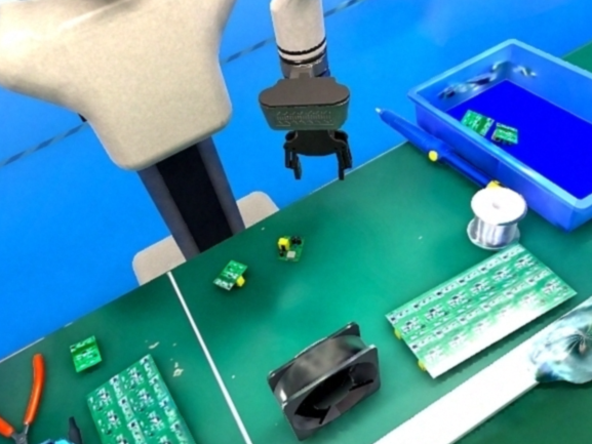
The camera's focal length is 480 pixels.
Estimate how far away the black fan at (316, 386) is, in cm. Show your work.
True size ≈ 11.9 cm
Edges: (281, 410), (375, 347)
Size in the image = √((375 - 281)² + (410 - 347)²) = 113 px
Distance from the camera = focal length × true size / size in the image = 480 × 11.9 / 113 = 50.5 cm
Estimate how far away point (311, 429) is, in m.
0.565
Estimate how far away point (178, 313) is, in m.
0.736
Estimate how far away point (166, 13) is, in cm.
61.2
